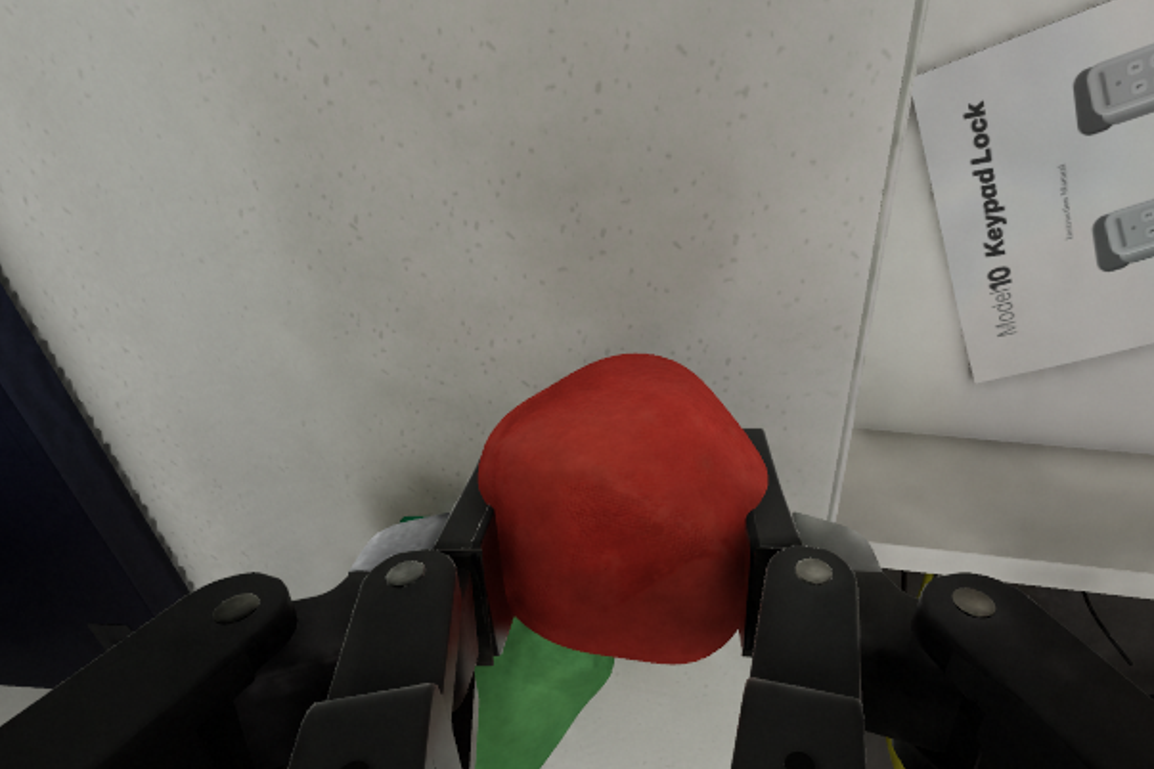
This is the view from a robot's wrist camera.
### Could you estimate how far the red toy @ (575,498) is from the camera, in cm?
The camera is 9.0 centimeters from the red toy @ (575,498).

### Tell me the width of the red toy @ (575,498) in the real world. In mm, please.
42 millimeters wide.

